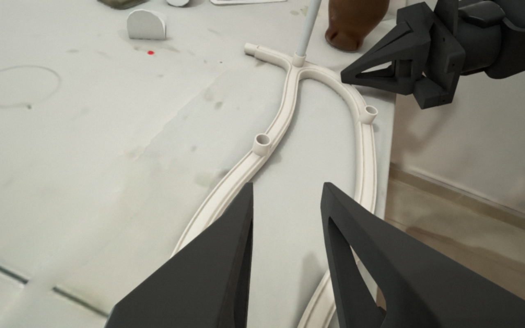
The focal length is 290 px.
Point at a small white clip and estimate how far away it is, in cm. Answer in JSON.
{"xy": [146, 26], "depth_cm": 33.4}
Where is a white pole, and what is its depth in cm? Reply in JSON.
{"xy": [301, 52], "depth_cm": 32.4}
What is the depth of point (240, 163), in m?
0.237
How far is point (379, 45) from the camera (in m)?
0.303
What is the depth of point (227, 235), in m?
0.073
